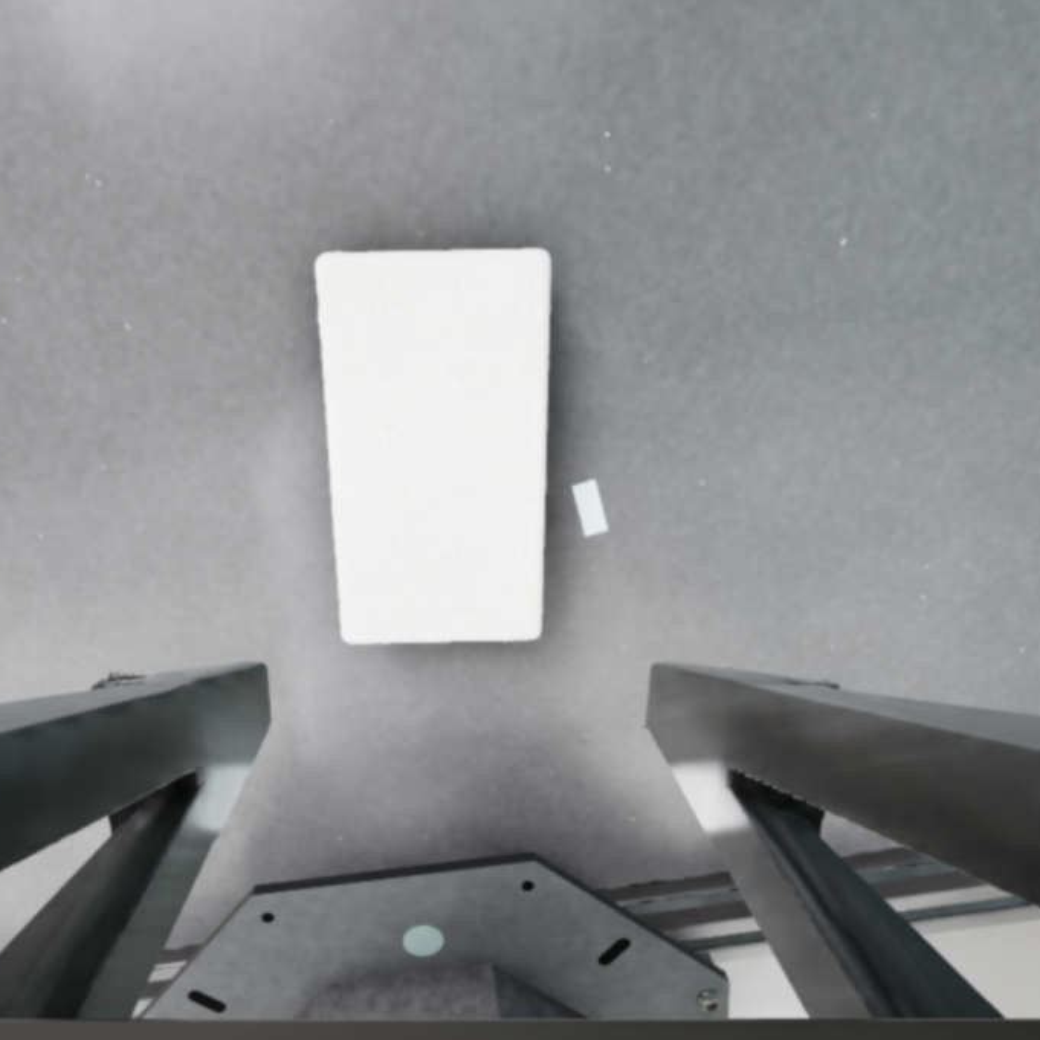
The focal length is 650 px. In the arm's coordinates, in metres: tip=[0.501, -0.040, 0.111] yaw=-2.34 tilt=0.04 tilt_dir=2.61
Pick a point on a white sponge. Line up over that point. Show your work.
White sponge: pixel (436, 573)
Where the gripper would land: (449, 544)
Offset right in the picture ≈ -0.004 m
Offset up in the picture ≈ -0.009 m
Picture right, in the arm's axes = (cos(yaw), sin(yaw)) = (cos(-2.34), sin(-2.34)) = (-0.696, -0.718)
Picture up, in the arm's axes = (-sin(yaw), cos(yaw)) = (0.718, -0.696)
Move = offset right · picture right + offset up · picture up = -0.004 · (-0.696, -0.718) + (-0.009) · (0.718, -0.696) = (-0.004, 0.009) m
Target = tip + move = (0.501, -0.040) + (-0.004, 0.009) = (0.497, -0.031) m
Length of the move = √((-0.004)² + 0.009²) = 0.010 m
Lined up before the move (within 0.02 m)? 0.010 < 0.02, so yes
